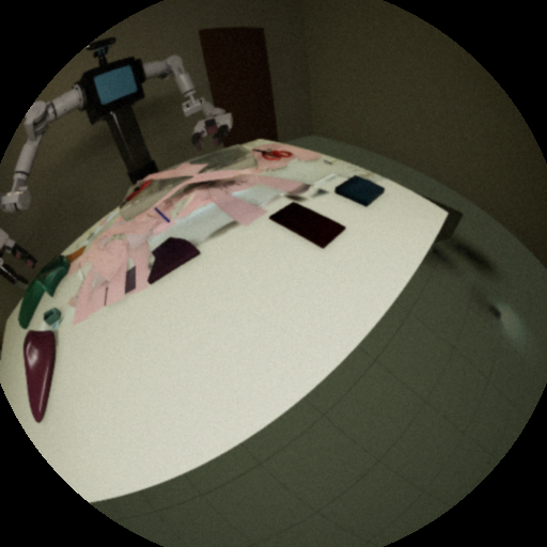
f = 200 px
What's the distance to the dark maroon phone at x=299, y=214 from the camera position (cm)? -> 42 centimeters
Depth estimate for the surface at x=284, y=145, please. In cm, please. -> 73 centimeters
Next, the distance between the grey cutting block at x=231, y=158 and the surface at x=138, y=93. In cm, please. -> 77 centimeters
